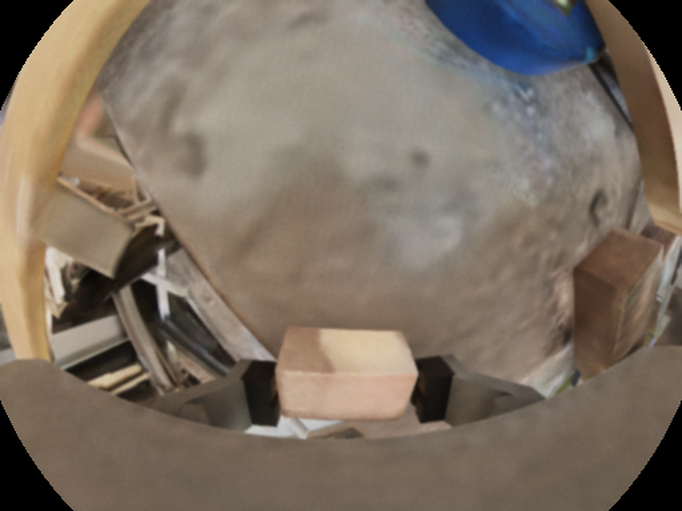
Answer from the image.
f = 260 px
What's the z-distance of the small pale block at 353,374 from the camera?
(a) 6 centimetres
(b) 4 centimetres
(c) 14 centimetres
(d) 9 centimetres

(a) 6 centimetres

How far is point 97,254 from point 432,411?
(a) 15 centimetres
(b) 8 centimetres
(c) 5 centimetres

(a) 15 centimetres

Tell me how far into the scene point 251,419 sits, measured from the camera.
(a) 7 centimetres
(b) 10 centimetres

(a) 7 centimetres

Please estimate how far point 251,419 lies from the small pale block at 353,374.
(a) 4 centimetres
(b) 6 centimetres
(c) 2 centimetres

(a) 4 centimetres

